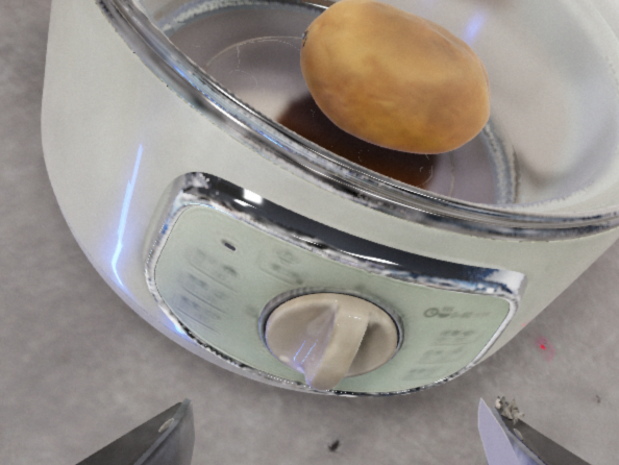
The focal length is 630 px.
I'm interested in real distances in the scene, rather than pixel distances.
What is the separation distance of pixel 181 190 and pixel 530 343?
0.223 m

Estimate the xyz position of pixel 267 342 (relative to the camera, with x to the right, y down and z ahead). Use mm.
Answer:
(-12, 33, 189)

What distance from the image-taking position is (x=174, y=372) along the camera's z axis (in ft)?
0.837

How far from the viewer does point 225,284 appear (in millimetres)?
183

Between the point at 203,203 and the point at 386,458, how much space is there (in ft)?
0.497

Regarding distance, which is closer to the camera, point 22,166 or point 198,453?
point 198,453

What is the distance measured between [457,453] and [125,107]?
0.659 ft

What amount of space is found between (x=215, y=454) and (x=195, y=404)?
21mm

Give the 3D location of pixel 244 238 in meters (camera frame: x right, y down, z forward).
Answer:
(-0.017, 0.001, 0.170)

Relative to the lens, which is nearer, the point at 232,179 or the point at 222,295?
the point at 232,179

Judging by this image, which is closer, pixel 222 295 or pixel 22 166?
pixel 222 295

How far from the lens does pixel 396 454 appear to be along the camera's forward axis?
0.871 ft

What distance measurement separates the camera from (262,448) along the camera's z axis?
0.249m

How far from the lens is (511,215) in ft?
0.527

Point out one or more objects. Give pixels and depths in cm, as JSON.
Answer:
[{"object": "green electric pot", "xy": [410, 288], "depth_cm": 17.3}]

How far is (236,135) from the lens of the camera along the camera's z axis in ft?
0.508

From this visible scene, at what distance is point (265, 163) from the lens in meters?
0.156

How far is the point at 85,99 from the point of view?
7.46 inches
